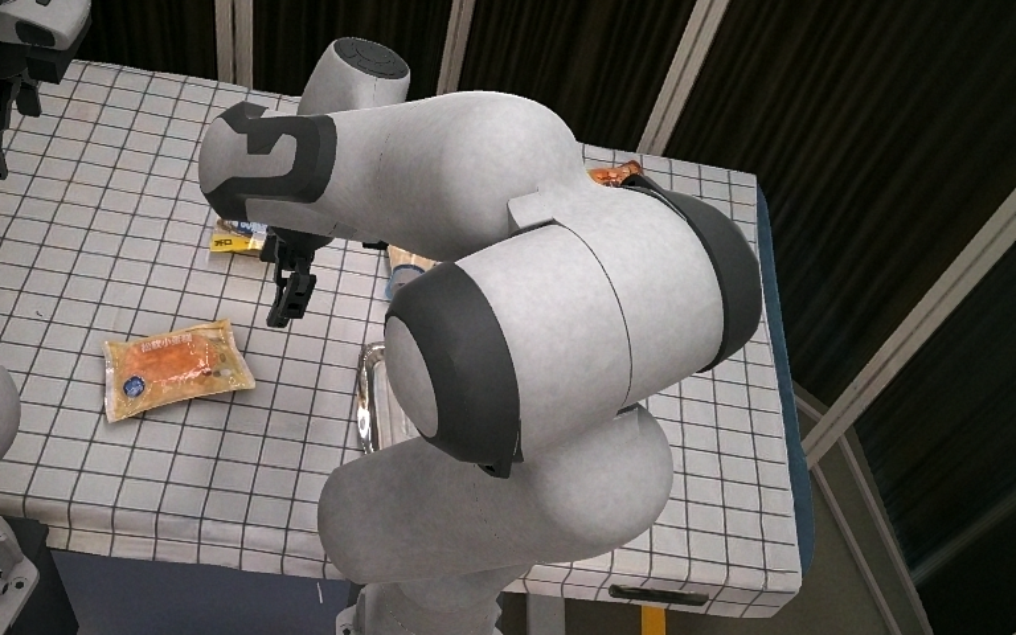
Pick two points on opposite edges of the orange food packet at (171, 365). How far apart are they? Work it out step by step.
Real size ≈ 15.6 cm
Edge pixels: (105, 381), (238, 349)
Size in pixels = √((238 − 105)² + (381 − 349)²) = 137 px
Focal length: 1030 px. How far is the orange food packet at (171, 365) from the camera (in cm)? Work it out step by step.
Depth = focal length × real size ÷ size in pixels = 1030 × 15.6 ÷ 137 = 117.3 cm
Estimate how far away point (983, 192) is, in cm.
164.3
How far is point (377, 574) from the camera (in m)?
0.795
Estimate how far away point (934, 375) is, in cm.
183.9
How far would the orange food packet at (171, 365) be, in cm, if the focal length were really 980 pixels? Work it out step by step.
Depth = focal length × real size ÷ size in pixels = 980 × 15.6 ÷ 137 = 111.6 cm
